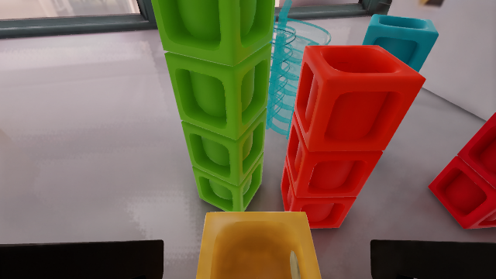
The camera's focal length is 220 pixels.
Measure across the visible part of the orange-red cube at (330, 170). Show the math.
True span ≈ 5.8 cm
Edges: (286, 150), (364, 185)
Span in the image = √((364 - 286)² + (185 - 150)²) = 85 px
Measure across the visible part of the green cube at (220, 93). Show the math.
True span ≈ 5.9 cm
Edges: (175, 98), (268, 89)
Span in the image = √((268 - 175)² + (98 - 89)²) = 93 px
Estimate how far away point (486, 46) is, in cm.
27.9
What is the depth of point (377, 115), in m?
0.114
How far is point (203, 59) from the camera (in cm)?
10.3
